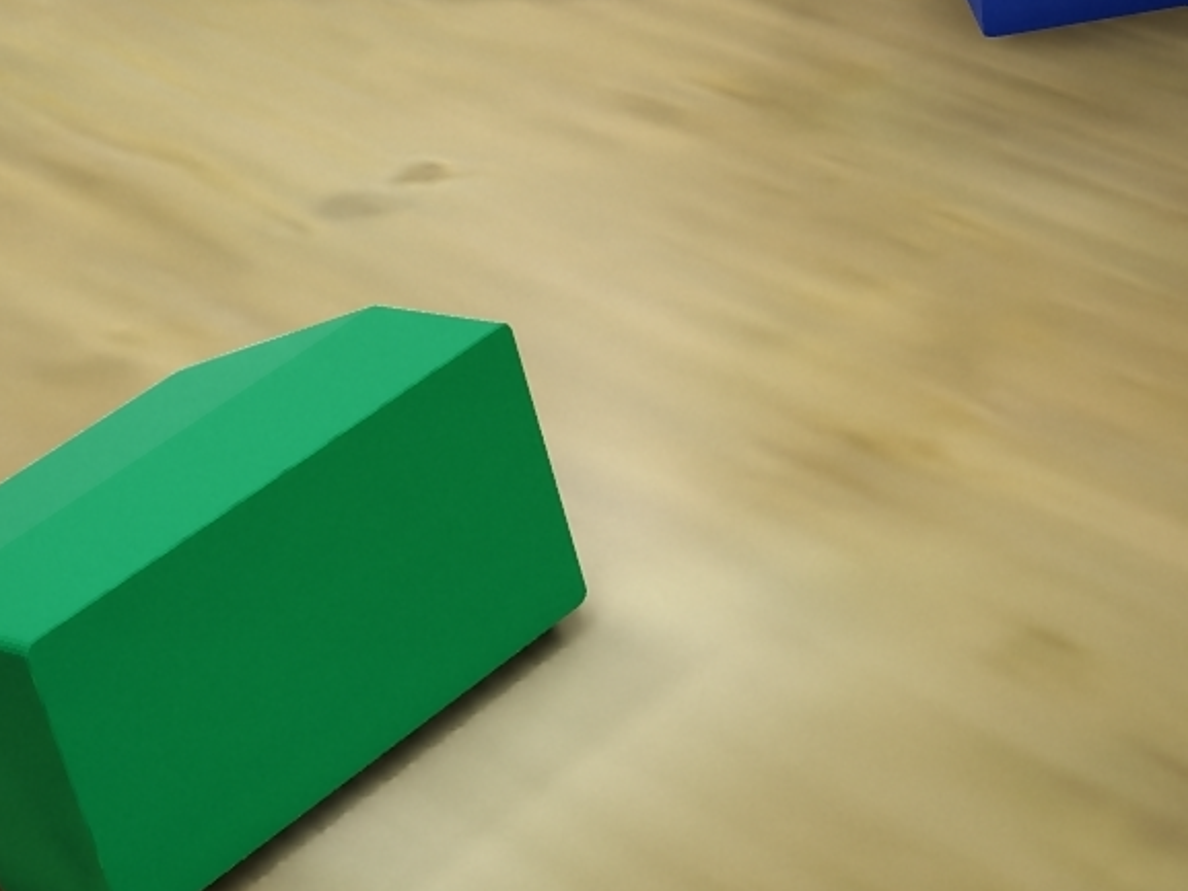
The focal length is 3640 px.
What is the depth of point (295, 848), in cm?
34.5
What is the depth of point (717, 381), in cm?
40.5
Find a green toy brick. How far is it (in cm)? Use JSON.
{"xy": [250, 636], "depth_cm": 33.6}
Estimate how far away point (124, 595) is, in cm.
32.5
